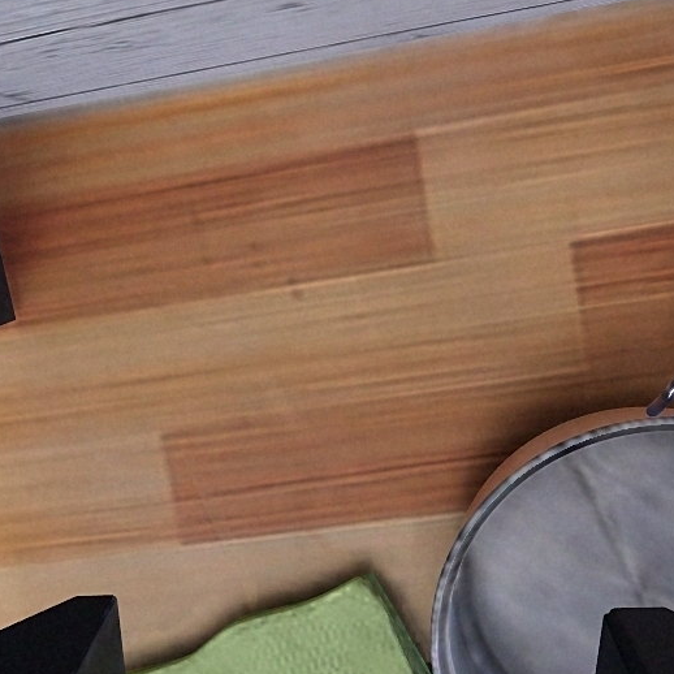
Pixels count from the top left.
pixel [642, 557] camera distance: 19.7 cm
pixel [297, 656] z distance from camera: 20.5 cm
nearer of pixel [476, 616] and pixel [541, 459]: pixel [541, 459]
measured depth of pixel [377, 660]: 20.3 cm
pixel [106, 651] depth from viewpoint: 8.6 cm
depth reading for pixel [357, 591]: 20.0 cm
